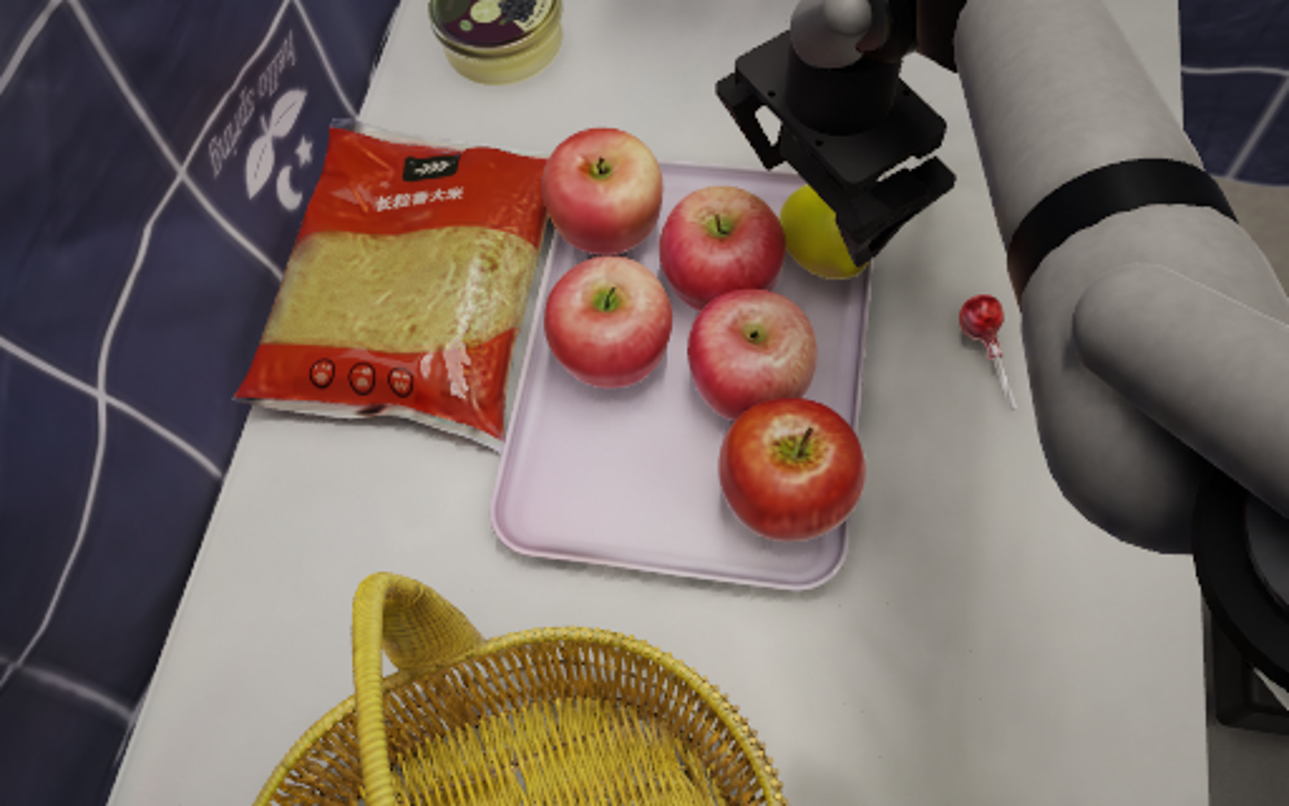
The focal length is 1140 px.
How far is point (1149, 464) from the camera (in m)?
0.276
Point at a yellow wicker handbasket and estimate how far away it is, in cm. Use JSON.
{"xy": [396, 613], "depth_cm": 51.0}
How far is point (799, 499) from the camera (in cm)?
62.4
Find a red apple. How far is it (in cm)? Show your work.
Position in the image: (602, 303)
Opposite edges: (607, 256), (607, 387)
Apparent size = 387 - 256 = 131 px
True size ≈ 8.1 cm
Depth = focal length · true size / apparent size = 1140 · 8.1 / 131 = 70.5 cm
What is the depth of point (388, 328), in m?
0.725
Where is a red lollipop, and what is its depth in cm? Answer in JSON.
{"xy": [980, 316], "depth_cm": 71.9}
